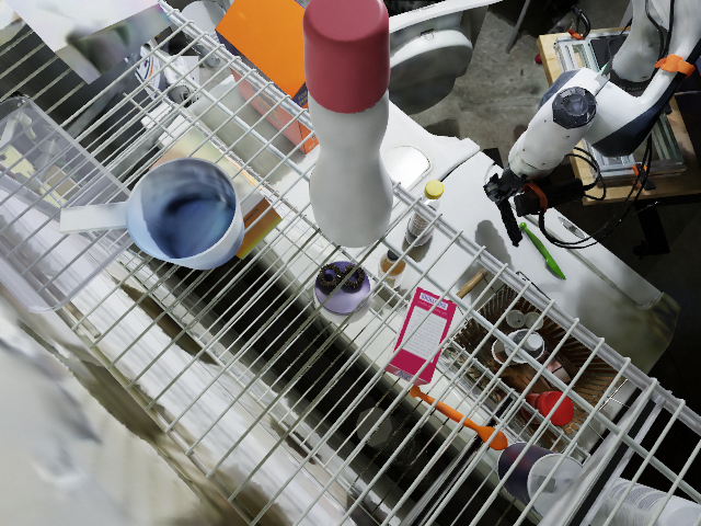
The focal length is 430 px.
Q: The blue container at (157, 218) is how far from the camera? Report lengths in centimetres.
A: 38.9
Q: how far away is the white bottle at (354, 140) from the camera in this shot
Report lengths in centimetres.
A: 25.0
Q: Tell me how far into the scene pixel (588, 278) sits, measured from the camera. Report lengths in centimetres.
A: 109.9
Q: Judging from the image, how far is the white bottle at (354, 140) from the blue container at (157, 218)? Report lengths in centimetres.
A: 22.5
Q: For this image, determine the depth of pixel (36, 393). Report lengths in centimetres.
A: 29.6
Q: From where the camera stands, is pixel (700, 250) or pixel (124, 210) closer?
A: pixel (124, 210)
